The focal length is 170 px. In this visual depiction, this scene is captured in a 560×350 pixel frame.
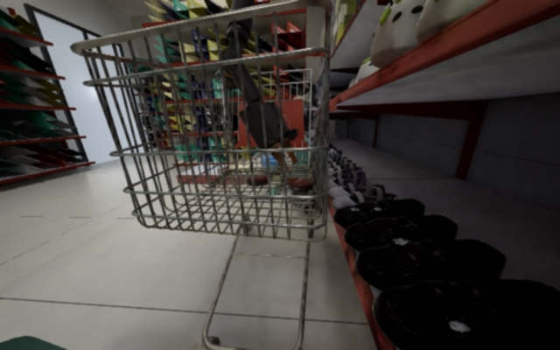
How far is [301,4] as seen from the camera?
0.15m

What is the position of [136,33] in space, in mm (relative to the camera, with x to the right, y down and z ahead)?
(-144, -143, 176)

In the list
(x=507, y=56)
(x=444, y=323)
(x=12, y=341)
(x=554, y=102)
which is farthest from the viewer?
(x=554, y=102)

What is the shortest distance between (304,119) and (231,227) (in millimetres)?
1950

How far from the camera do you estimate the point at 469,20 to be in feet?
0.43

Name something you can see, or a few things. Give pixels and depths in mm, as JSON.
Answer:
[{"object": "wire basket trolley", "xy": [294, 122], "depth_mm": 688}]

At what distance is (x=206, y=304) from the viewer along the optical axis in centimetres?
64.7

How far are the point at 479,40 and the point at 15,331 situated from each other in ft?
4.19

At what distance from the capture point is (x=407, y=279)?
276 mm

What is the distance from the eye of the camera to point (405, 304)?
0.761ft

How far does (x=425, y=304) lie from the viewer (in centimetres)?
22.8

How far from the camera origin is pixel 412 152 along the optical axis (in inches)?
43.43

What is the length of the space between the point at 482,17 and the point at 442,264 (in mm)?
315

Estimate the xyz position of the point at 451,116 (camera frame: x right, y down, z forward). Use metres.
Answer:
(0.692, -0.235, 0.707)

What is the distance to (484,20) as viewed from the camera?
4.69 inches

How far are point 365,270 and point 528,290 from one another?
7.87 inches

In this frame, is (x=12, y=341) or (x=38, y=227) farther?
(x=38, y=227)

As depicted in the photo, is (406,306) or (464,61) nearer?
(464,61)
